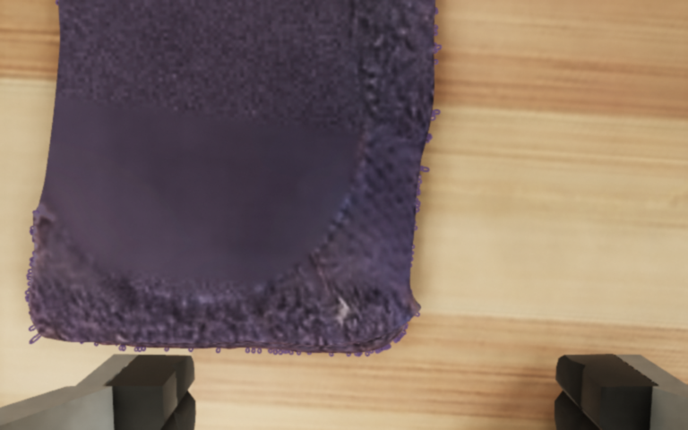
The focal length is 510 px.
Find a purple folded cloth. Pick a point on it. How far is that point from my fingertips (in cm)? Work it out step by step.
Where the fingertips would meet: pixel (374, 387), depth ~ 10.3 cm
Purple folded cloth: pixel (209, 237), depth ~ 13.4 cm
Ahead = object depth - fingertip depth = 13.4 - 10.3 = 3.1 cm
Right of the fingertips ~ -4.2 cm
Down from the fingertips ~ -2.9 cm
Straight-line distance = sqrt(ahead**2 + right**2 + down**2) = sqrt(3.1**2 + (-4.2)**2 + (-2.9)**2) = 6.0 cm
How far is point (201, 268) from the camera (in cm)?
13.5
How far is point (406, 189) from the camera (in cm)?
13.2
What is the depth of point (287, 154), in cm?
13.0
